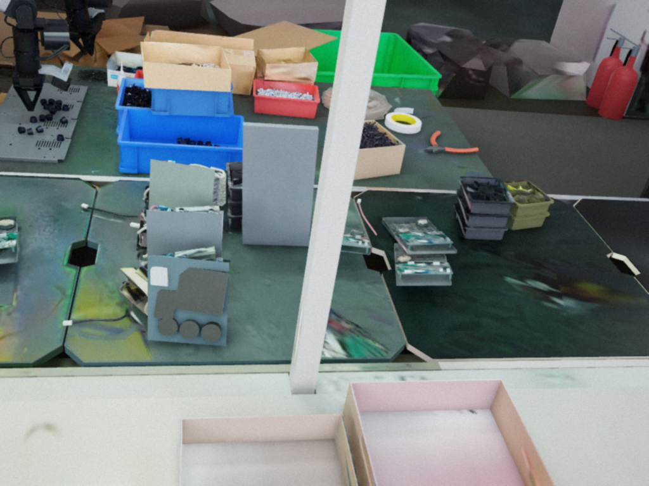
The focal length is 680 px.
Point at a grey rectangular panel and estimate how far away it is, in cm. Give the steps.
Location: (274, 163)
Edges: (242, 183), (313, 185)
Size in the image = √((313 − 242)² + (185 − 183)²) = 71 px
Real size ≈ 14.5 cm
Depth = focal length × real size / size in the image = 680 × 14.5 / 71 = 138.9 cm
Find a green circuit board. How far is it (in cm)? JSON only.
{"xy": [409, 239], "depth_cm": 148.1}
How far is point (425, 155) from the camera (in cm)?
196.4
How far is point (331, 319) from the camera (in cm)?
129.9
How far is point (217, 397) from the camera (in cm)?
111.1
